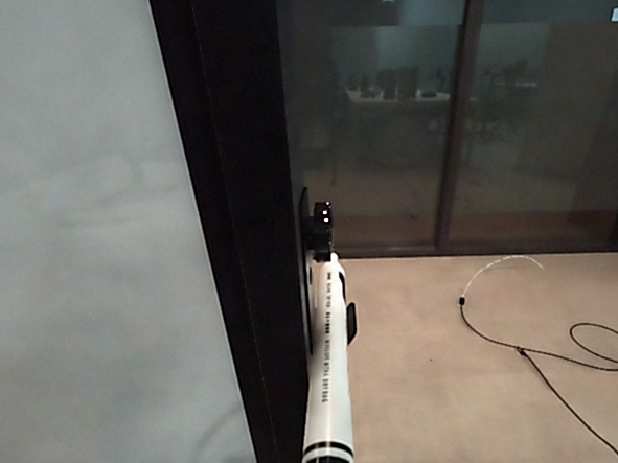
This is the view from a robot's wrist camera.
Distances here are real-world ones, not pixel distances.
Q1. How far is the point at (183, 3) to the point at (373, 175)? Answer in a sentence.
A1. The actual distance between the point at (183, 3) and the point at (373, 175) is close to 1857 millimeters.

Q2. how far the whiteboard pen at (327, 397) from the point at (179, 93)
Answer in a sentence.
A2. Measured point to point, the whiteboard pen at (327, 397) and the point at (179, 93) are 106 millimeters apart.

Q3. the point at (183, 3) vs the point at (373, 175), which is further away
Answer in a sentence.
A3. Between the point at (183, 3) and the point at (373, 175), the object deeper in the scene is the point at (373, 175).

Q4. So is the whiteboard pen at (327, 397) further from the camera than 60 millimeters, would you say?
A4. Yes

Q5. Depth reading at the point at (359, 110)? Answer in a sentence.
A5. Looking through the camera, the point at (359, 110) is about 1774 millimeters away.

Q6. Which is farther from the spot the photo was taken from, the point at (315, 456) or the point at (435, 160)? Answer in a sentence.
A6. Seen from the camera, of the point at (315, 456) and the point at (435, 160) the further one is the point at (435, 160).

